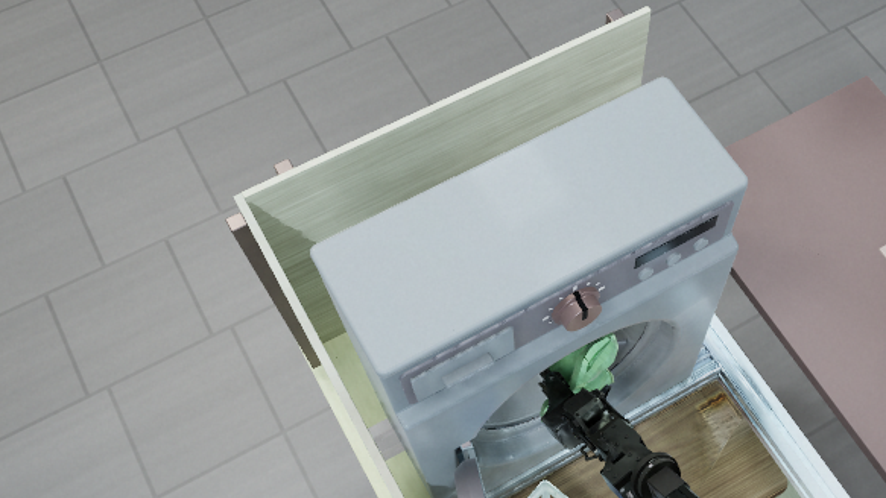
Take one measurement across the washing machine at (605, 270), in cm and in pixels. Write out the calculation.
Real size ≈ 37.7 cm
Edges: (371, 384), (739, 206)
Size in pixels = √((739 − 371)² + (384 − 206)²) = 409 px
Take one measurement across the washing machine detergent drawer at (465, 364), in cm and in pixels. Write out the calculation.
Real size ≈ 9.9 cm
Edges: (414, 391), (513, 339)
Size in pixels = √((513 − 414)² + (391 − 339)²) = 112 px
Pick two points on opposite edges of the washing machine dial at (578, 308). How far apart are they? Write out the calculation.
Real size ≈ 4.8 cm
Edges: (556, 324), (600, 295)
Size in pixels = √((600 − 556)² + (324 − 295)²) = 53 px
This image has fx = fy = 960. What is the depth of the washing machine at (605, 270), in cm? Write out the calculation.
Depth = focal length × real size / size in pixels = 960 × 37.7 / 409 = 88.5 cm
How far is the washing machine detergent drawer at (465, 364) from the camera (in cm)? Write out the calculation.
Depth = focal length × real size / size in pixels = 960 × 9.9 / 112 = 84.9 cm
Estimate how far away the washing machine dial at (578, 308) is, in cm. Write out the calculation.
Depth = focal length × real size / size in pixels = 960 × 4.8 / 53 = 86.9 cm
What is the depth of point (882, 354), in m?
1.466
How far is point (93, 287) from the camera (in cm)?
232.2
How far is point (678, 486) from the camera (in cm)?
83.2
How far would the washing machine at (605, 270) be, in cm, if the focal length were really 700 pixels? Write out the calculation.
Depth = focal length × real size / size in pixels = 700 × 37.7 / 409 = 64.5 cm
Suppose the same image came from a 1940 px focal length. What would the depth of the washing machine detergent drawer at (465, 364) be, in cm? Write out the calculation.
Depth = focal length × real size / size in pixels = 1940 × 9.9 / 112 = 171.5 cm
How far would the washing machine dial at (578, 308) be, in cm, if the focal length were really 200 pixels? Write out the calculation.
Depth = focal length × real size / size in pixels = 200 × 4.8 / 53 = 18.1 cm
